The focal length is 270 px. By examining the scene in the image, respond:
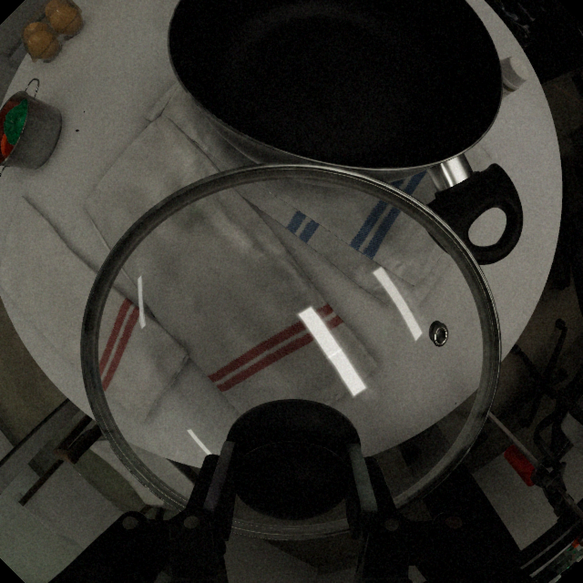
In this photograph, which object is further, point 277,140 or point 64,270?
point 64,270

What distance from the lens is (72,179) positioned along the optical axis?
228mm

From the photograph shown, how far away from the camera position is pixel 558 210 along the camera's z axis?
0.235 metres

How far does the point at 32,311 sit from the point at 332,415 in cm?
40.8

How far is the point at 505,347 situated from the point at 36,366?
201.8 cm

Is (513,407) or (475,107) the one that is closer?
(475,107)

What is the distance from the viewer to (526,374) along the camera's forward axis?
1.078m

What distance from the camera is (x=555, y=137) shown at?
0.691ft

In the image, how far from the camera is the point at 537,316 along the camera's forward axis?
1.001 m

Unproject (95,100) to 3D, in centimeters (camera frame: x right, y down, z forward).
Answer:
(-23.3, -22.7, 20.6)

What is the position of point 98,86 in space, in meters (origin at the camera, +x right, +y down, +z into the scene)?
(-0.232, -0.247, 0.201)

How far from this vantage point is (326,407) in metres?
0.099

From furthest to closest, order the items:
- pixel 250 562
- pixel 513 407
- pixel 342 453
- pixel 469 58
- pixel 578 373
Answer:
pixel 250 562, pixel 513 407, pixel 578 373, pixel 469 58, pixel 342 453

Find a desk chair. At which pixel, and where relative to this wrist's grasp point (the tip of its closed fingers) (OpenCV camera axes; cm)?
[571,410], offset (112.5, 40.8, 49.2)

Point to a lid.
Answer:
(271, 331)

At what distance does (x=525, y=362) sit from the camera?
95.0 cm

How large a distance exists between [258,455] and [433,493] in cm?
37.3

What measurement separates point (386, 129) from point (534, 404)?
1.726m

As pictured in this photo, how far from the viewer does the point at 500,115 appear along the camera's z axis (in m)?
0.212
